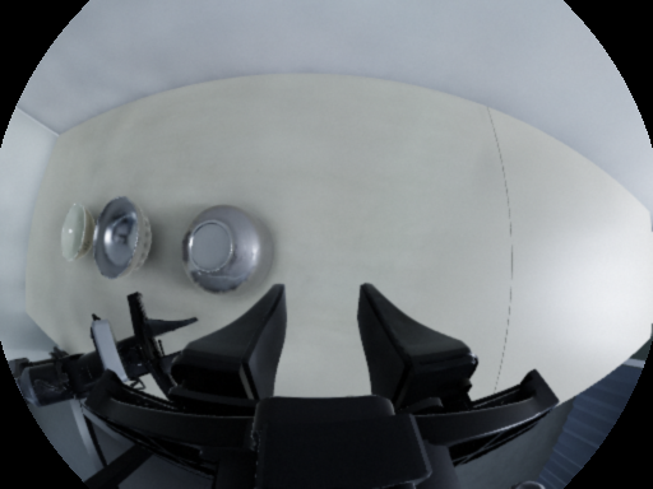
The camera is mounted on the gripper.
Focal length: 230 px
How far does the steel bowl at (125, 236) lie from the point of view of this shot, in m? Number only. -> 0.324
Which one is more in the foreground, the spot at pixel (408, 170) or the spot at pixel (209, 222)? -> spot at pixel (209, 222)
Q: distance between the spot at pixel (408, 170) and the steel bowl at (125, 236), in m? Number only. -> 0.517
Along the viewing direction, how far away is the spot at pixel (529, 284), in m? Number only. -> 0.316
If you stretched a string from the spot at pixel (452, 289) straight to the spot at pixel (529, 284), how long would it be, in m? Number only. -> 0.186
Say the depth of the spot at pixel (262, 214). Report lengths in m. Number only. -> 0.338
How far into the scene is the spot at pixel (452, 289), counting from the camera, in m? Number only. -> 0.318
